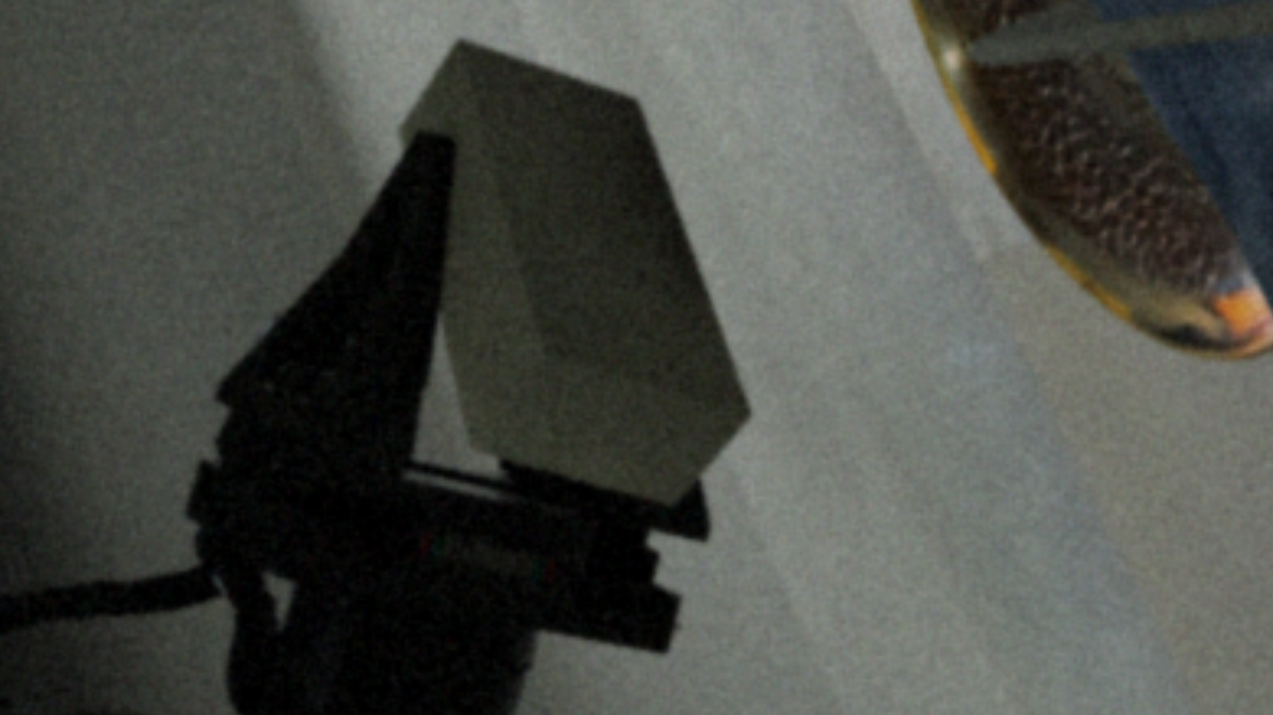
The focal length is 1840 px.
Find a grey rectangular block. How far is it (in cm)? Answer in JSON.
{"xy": [540, 344], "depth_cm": 35.9}
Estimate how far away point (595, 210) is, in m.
0.408
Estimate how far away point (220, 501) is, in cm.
40.9
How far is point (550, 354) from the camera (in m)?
0.358
